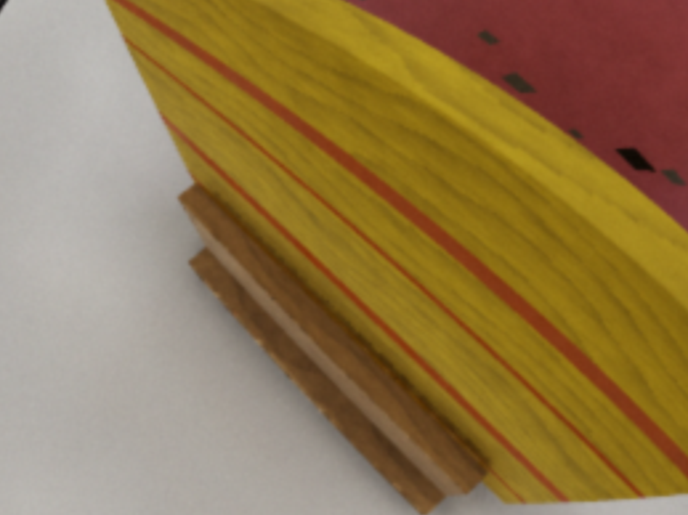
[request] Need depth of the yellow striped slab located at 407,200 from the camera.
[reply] 0.061 metres.
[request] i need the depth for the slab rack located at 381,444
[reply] 0.143 metres.
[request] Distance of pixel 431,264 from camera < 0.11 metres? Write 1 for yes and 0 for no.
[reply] 1
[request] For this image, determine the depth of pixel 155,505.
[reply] 0.145 metres.
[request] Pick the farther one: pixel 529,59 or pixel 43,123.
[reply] Pixel 43,123.
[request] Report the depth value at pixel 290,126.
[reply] 0.073 metres.
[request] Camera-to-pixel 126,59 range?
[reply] 0.253 metres.
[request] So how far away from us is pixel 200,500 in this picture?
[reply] 0.146 metres.
